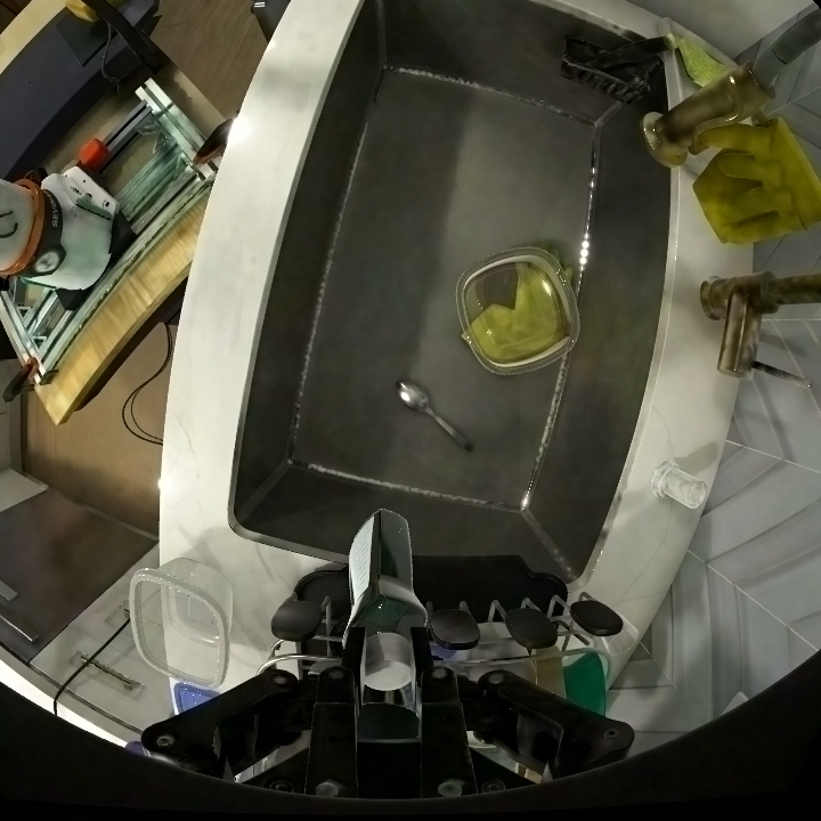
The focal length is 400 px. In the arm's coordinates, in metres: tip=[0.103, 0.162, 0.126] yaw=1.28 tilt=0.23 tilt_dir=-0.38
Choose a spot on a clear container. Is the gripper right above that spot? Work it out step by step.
Clear container: at (171, 596)
Where the gripper would land: (388, 597)
Gap right in the image: about -0.259 m
Gap up in the image: about -0.162 m
Image right, in the arm's axes = (cos(yaw), sin(yaw)) = (cos(1.28), sin(1.28)) = (0.287, 0.958)
Image up, in the arm's axes = (-sin(yaw), cos(yaw)) = (-0.958, 0.287)
Move = gap right * image right + gap up * image up = -0.259 * (0.287, 0.958) + (-0.162) * (-0.958, 0.287) = (0.081, -0.295) m
New position = tip + move = (0.103, 0.162) + (0.081, -0.295) = (0.184, -0.133) m
Length of the move = sqrt(0.081^2 + (-0.295)^2) = 0.306 m
Lined up (within 0.02 m)? 0.306 >= 0.02, so no
